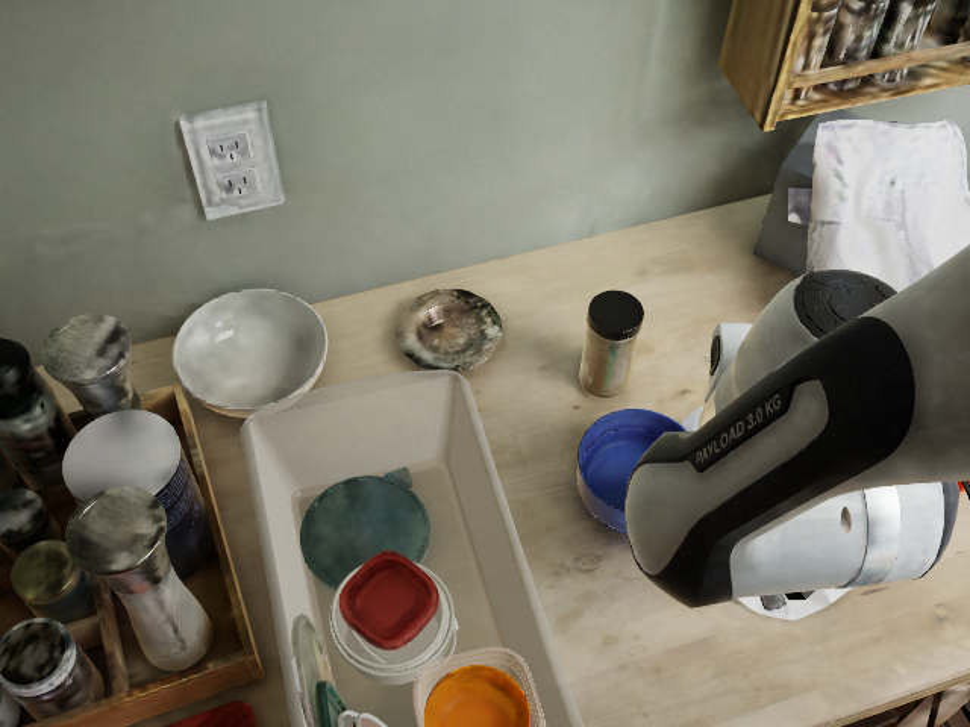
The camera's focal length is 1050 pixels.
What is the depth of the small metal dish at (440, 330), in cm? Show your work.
Real size ≈ 10.3 cm
Opposite edges: (395, 330), (501, 330)
Size in the image = 501 - 395 = 106 px
Depth = focal length · real size / size in the image = 1050 · 10.3 / 106 = 102.0 cm
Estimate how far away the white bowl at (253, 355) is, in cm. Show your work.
Real size ≈ 14.2 cm
Opposite edges: (178, 380), (321, 318)
Size in the image = √((321 - 178)² + (380 - 318)²) = 156 px
Depth = focal length · real size / size in the image = 1050 · 14.2 / 156 = 95.6 cm
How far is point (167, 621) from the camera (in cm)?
77.4
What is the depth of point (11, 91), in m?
0.780
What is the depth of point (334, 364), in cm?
102.0
